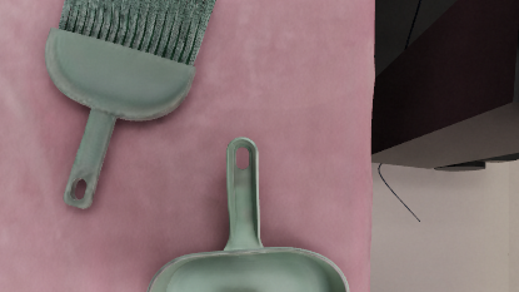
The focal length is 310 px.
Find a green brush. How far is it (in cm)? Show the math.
Location: (145, 55)
Edges: (47, 72), (176, 108)
Apparent size = √((176 − 47)² + (108 − 72)²) = 134 px
Real size ≈ 10.4 cm
Depth = focal length × real size / apparent size = 310 × 10.4 / 134 = 24.1 cm
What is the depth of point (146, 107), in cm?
23.8
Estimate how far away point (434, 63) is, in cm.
36.6
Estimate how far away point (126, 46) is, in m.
0.24
